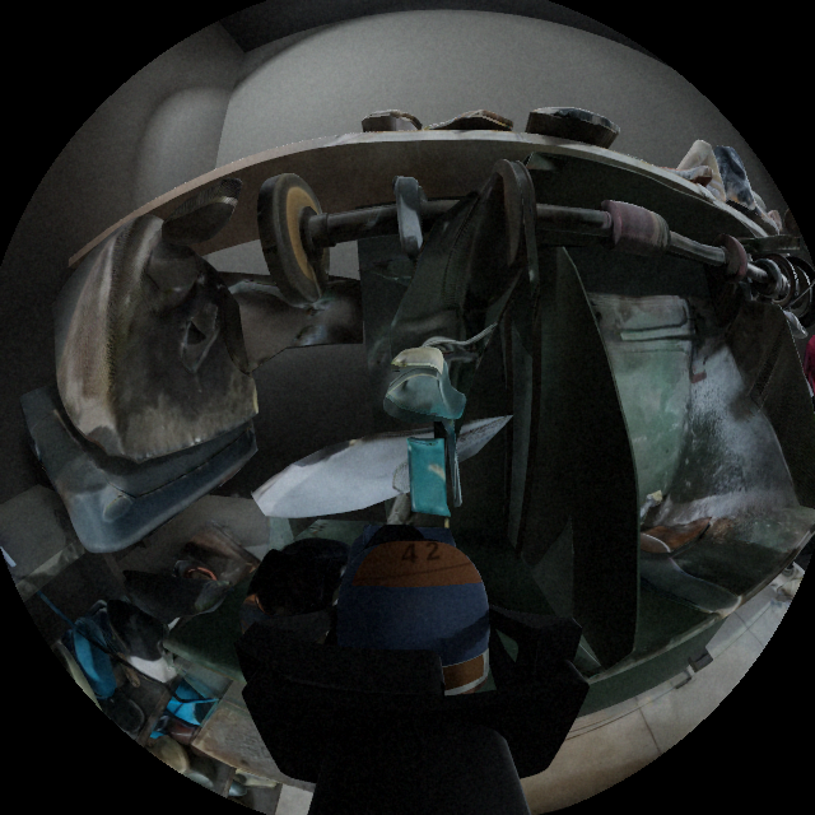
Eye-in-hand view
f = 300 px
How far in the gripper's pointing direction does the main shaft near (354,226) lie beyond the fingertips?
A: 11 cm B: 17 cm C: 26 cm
A: 11 cm

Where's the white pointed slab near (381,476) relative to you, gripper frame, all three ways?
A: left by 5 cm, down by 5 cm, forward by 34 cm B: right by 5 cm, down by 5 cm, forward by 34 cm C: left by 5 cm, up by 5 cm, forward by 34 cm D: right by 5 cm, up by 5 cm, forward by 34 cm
C: left by 5 cm, up by 5 cm, forward by 34 cm

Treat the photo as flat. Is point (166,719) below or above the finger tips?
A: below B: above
A: below

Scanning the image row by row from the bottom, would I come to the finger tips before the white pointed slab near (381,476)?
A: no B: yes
B: yes

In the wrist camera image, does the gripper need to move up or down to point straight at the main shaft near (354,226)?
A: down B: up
B: up

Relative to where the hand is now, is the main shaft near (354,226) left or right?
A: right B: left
B: left

